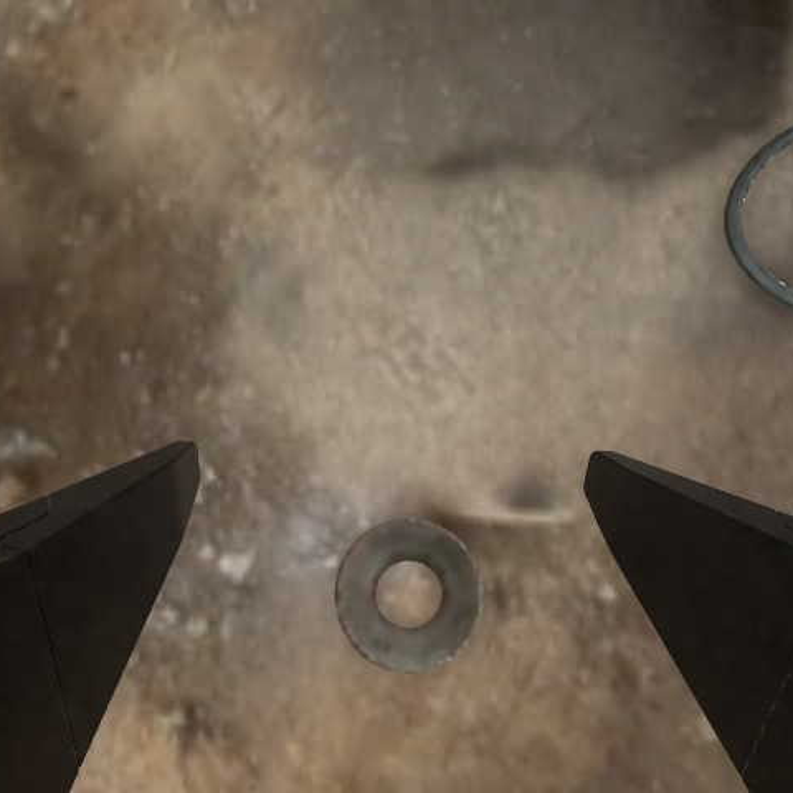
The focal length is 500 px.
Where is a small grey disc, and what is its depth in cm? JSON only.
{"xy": [455, 592], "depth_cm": 18.9}
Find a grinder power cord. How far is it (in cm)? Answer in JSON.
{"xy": [750, 263], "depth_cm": 19.6}
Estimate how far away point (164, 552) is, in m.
0.093
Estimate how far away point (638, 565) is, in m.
0.093
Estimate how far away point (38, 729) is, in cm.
6.2
